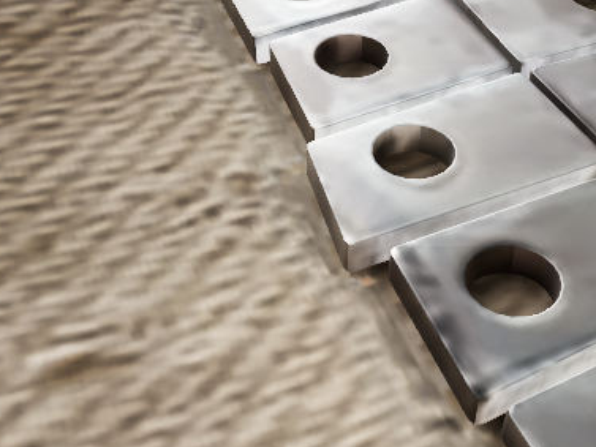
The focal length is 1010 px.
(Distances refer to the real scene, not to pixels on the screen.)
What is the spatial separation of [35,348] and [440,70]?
0.074 metres

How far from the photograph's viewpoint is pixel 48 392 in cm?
11.4

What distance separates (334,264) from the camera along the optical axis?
132 mm

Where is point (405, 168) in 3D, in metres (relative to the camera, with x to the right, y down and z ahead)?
(0.016, -0.008, 0.146)

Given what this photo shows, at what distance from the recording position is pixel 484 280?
13.0cm

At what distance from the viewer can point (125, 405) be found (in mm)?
114

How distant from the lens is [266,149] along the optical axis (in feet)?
0.489

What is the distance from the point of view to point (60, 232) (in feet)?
0.436

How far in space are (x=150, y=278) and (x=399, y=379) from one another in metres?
0.034

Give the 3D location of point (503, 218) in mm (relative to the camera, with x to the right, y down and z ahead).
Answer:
(27, -1, 130)

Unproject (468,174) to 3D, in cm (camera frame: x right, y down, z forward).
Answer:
(2.3, -0.7, 13.6)

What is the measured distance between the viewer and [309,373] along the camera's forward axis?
4.73 inches

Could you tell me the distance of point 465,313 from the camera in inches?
4.69

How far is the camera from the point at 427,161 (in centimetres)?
14.6
